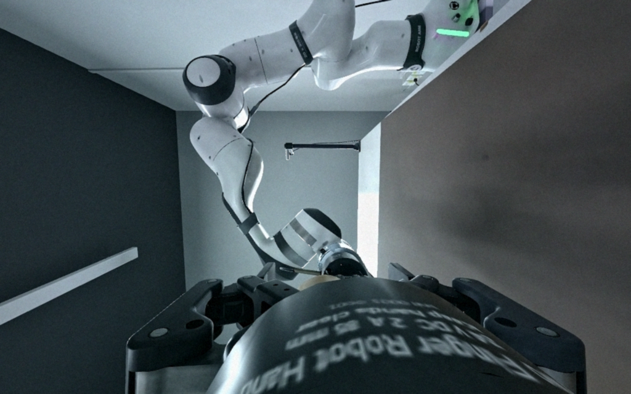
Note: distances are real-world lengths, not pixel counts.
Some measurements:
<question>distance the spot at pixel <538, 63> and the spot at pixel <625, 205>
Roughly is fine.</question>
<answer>20 centimeters</answer>
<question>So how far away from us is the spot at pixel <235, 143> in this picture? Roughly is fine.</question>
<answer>49 centimeters</answer>
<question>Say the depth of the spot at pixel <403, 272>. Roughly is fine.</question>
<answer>14 centimeters</answer>
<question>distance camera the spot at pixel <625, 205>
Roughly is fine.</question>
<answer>21 centimeters</answer>
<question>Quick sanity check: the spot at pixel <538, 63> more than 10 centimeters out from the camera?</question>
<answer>Yes</answer>
